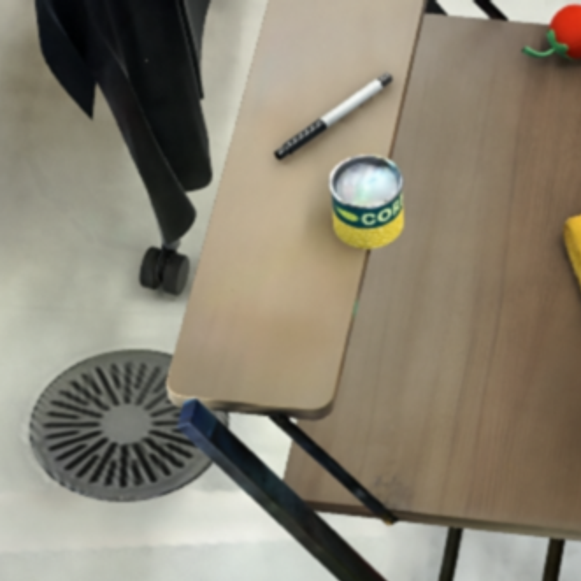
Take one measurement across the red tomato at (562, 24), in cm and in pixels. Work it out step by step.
Actual size ≈ 4.8 cm
Endpoints: (561, 55), (563, 7)
Size in the image = √((563 − 561)² + (55 − 7)²) = 48 px
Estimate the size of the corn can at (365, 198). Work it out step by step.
Actual size ≈ 8.5 cm
Endpoints: (365, 154), (365, 248)
Size in the image = 248 − 154 = 94 px
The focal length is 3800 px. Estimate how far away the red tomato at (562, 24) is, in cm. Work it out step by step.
Depth = focal length × actual size / size in the image = 3800 × 4.8 / 48 = 380.0 cm
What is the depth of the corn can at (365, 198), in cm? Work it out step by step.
Depth = focal length × actual size / size in the image = 3800 × 8.5 / 94 = 343.6 cm
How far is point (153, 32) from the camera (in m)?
4.229
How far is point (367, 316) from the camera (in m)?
3.521
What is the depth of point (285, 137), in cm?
350.1
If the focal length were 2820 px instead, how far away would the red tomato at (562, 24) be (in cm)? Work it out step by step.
Depth = focal length × actual size / size in the image = 2820 × 4.8 / 48 = 282.0 cm
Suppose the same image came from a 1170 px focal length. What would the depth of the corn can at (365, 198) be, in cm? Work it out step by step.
Depth = focal length × actual size / size in the image = 1170 × 8.5 / 94 = 105.8 cm
